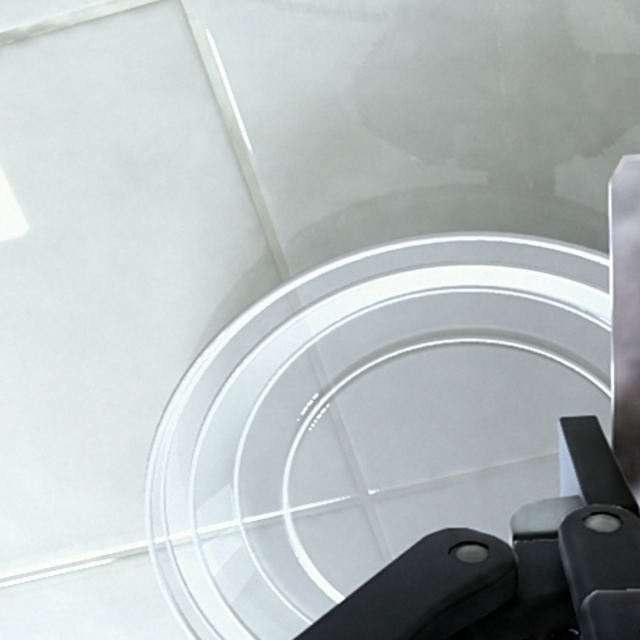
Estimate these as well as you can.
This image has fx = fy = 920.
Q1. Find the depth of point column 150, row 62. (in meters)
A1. 0.232 m

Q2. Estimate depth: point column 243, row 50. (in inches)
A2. 9.0 in

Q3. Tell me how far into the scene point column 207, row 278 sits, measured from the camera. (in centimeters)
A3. 25.6 cm

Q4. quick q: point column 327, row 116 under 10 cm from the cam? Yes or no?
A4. No

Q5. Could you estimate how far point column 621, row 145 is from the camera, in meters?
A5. 0.228 m

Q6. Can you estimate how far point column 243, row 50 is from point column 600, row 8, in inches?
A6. 3.4 in

